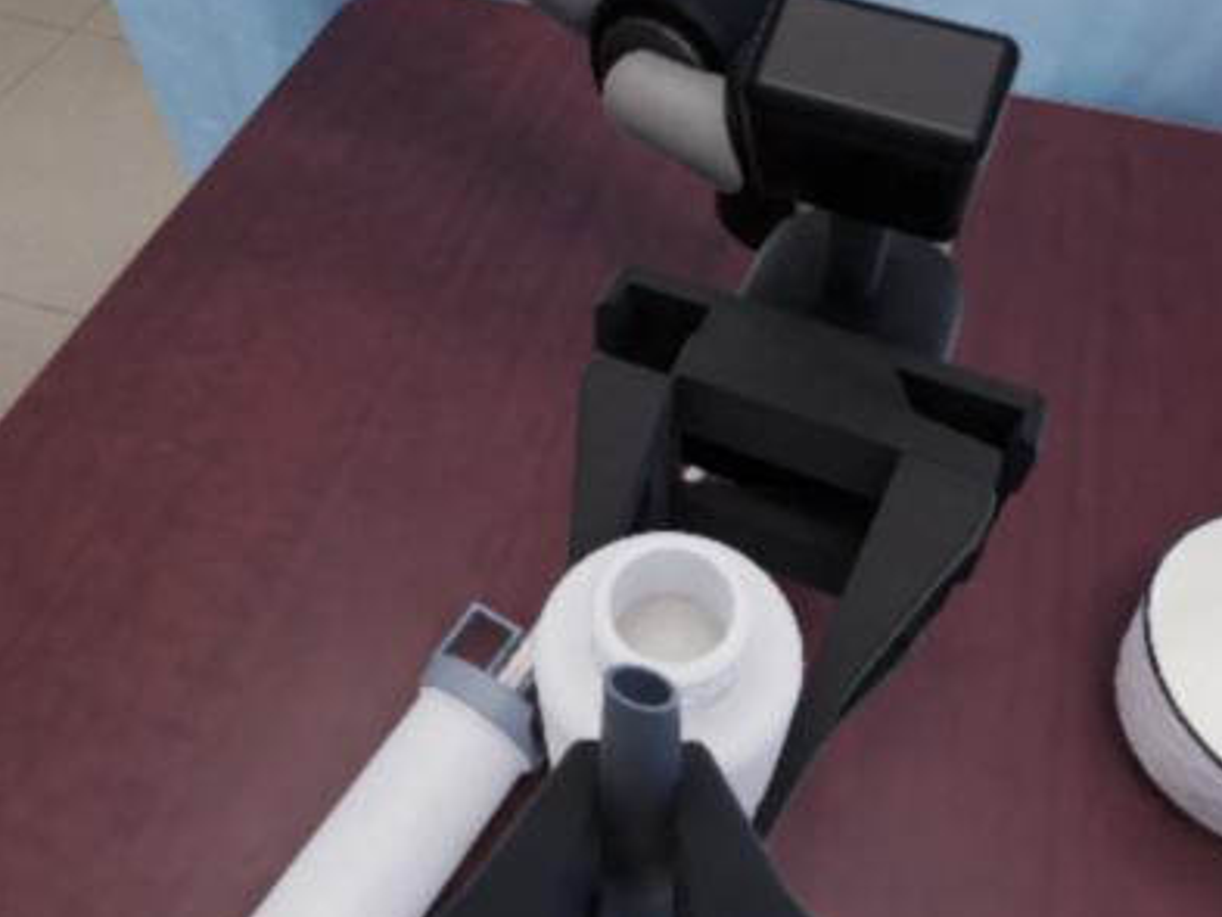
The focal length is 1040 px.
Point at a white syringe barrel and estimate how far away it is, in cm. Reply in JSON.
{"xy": [365, 915], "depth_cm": 31.4}
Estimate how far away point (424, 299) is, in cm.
51.9
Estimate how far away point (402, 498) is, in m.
0.45
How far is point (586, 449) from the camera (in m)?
0.22
